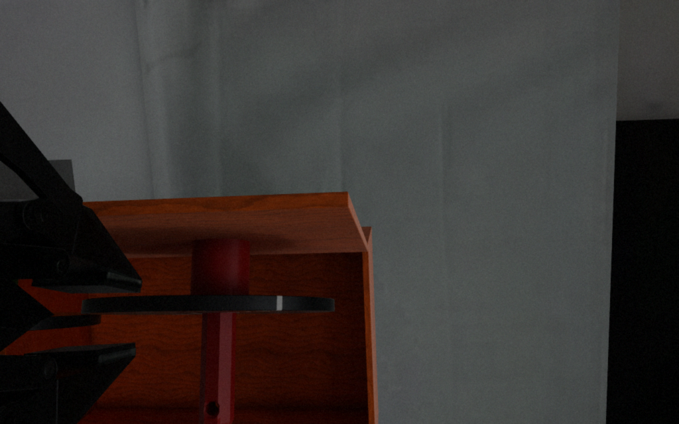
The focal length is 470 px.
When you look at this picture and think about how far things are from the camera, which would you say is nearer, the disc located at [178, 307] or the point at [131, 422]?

disc located at [178, 307]

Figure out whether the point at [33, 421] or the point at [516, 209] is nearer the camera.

point at [33, 421]

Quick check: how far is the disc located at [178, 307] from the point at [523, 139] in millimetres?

980

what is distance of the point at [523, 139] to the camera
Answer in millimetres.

1037

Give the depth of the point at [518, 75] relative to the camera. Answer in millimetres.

1020

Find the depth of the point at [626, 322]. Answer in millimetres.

1141

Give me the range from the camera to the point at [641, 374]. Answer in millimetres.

1154

